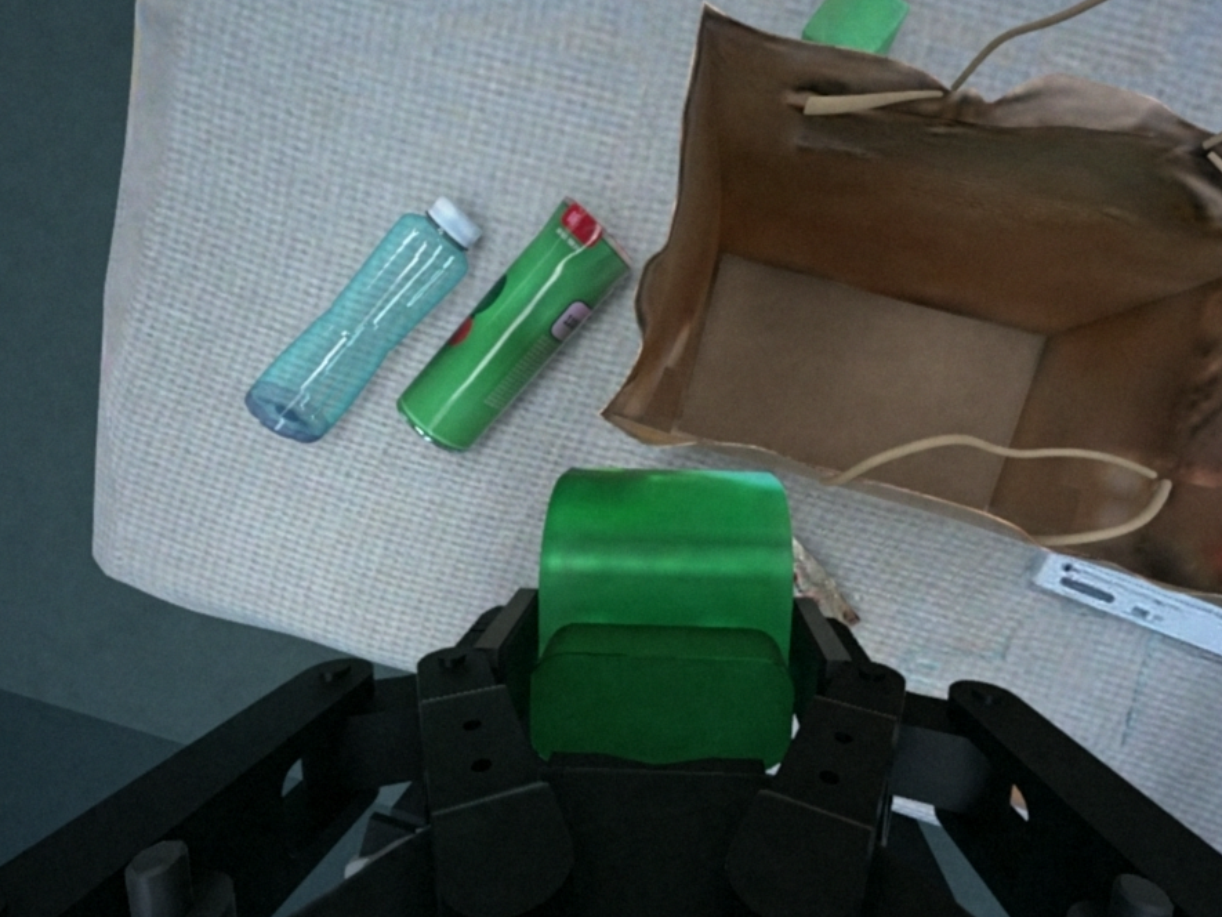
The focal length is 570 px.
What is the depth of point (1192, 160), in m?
0.23
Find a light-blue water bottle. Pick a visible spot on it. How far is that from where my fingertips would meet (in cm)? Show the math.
Where the fingertips would meet: at (665, 630), depth: about 14.9 cm
Light-blue water bottle: at (352, 356), depth: about 44.8 cm
Ahead = object depth - fingertip depth = 44.8 - 14.9 = 29.9 cm
Right of the fingertips: about -25.1 cm
Down from the fingertips: about -13.5 cm
Total distance = sqrt(ahead^2 + right^2 + down^2) = sqrt(29.9^2 + (-25.1)^2 + (-13.5)^2) = 41.3 cm
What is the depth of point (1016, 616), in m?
0.49
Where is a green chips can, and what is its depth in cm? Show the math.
Location: (439, 399)
Edges: (417, 432), (603, 227)
Size in pixels = sqrt((603 - 417)^2 + (432 - 227)^2) = 277 px
Real size: about 20.7 cm
Depth = focal length * real size / size in pixels = 570 * 20.7 / 277 = 42.6 cm
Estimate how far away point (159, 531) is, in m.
0.53
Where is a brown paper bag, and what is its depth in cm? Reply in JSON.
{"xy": [1134, 350], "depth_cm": 36.5}
